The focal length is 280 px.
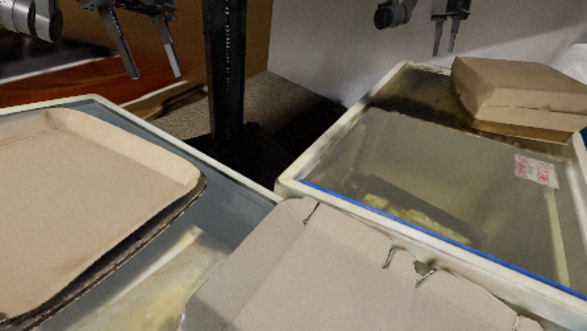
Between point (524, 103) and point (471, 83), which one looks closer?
point (524, 103)

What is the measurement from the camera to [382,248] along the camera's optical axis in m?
0.493

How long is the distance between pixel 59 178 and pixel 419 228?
64.9cm

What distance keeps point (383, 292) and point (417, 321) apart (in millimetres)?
64

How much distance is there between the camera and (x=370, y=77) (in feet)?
7.671

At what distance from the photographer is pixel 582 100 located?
2.411ft

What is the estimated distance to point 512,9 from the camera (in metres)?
1.662

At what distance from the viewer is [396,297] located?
431 millimetres

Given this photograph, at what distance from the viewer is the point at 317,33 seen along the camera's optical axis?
241.1 cm

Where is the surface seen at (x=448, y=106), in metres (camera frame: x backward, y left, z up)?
(-0.967, -0.554, 0.204)

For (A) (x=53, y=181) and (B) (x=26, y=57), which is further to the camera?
(B) (x=26, y=57)

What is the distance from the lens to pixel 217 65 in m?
1.133

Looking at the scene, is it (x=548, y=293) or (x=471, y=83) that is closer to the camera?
(x=548, y=293)

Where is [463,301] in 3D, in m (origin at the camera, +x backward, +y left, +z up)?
(-0.436, -0.290, -0.231)

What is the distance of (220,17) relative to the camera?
103.3 centimetres

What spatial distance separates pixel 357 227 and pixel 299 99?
7.053 feet

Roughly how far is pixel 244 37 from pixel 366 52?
57.69 inches
